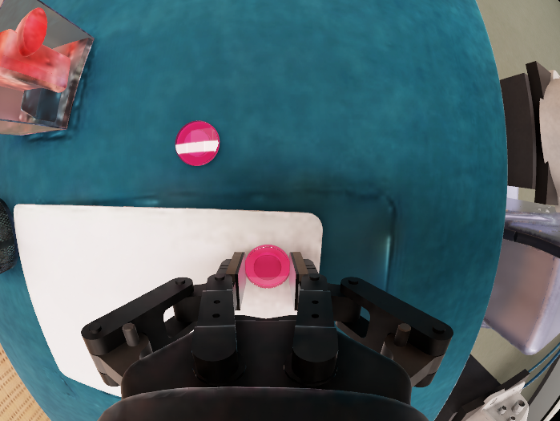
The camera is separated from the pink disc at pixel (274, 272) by 0.154 m.
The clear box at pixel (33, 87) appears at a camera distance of 0.091 m.
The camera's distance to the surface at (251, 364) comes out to 0.060 m.
